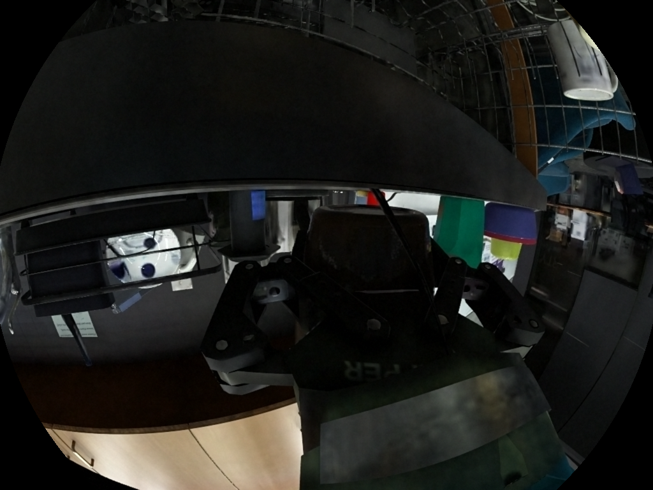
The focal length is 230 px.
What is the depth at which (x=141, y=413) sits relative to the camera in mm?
339

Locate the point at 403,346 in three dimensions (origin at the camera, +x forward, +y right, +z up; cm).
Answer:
(6.9, 2.6, -3.4)

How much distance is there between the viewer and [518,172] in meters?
0.140

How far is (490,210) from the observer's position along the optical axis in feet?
1.050

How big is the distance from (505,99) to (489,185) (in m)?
0.339

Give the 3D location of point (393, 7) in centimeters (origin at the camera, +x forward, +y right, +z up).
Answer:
(36.4, 17.9, 63.1)

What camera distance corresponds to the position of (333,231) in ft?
0.371

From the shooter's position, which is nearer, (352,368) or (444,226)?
(352,368)

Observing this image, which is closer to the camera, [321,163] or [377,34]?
[321,163]

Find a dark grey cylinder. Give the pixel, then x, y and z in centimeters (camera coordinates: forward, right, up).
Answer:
(250, 226), at (37.2, -12.7, 3.0)

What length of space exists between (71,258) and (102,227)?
0.257 ft

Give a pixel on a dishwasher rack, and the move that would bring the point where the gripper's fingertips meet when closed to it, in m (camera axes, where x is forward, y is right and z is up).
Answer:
(352, 23), offset (-0.026, -0.003, 0.197)

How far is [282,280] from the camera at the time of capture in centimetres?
11.1

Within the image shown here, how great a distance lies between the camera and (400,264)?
0.350ft

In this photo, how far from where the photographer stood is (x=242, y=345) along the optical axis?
66 millimetres

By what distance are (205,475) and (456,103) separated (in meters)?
1.175

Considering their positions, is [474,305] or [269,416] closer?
[474,305]

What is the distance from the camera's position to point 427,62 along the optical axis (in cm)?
35.1

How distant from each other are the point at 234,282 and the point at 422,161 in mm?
89
